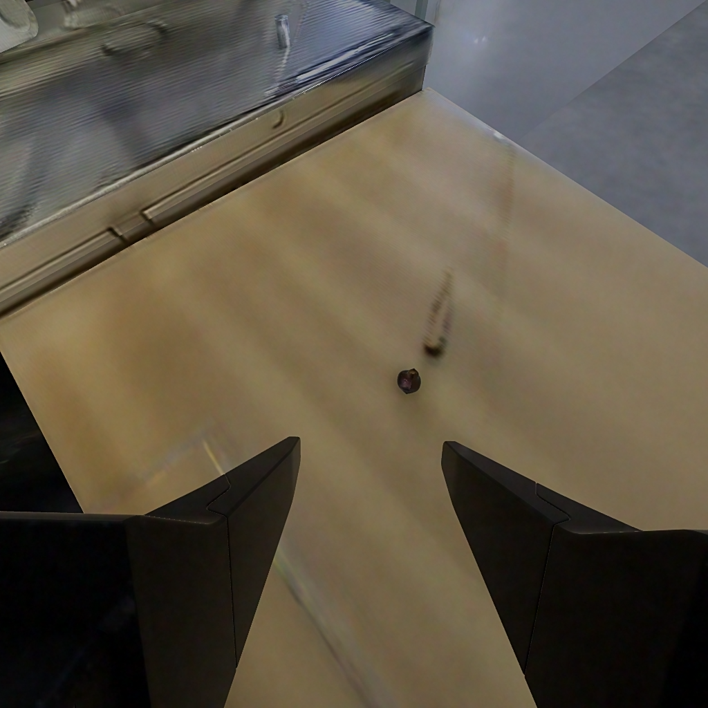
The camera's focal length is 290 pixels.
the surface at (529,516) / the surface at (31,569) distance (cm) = 7.9
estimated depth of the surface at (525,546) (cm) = 6.2
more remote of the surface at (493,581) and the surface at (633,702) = surface at (493,581)
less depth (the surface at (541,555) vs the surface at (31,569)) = surface at (31,569)
